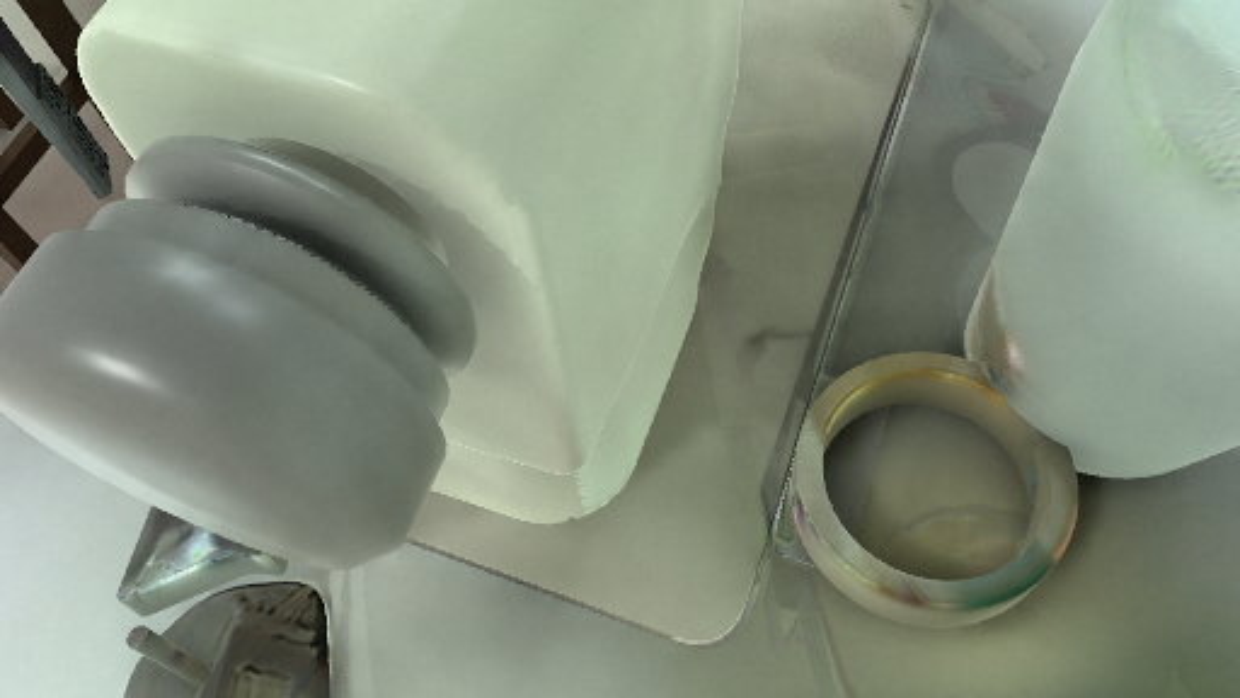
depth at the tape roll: 0.325 metres
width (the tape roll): 0.090 metres
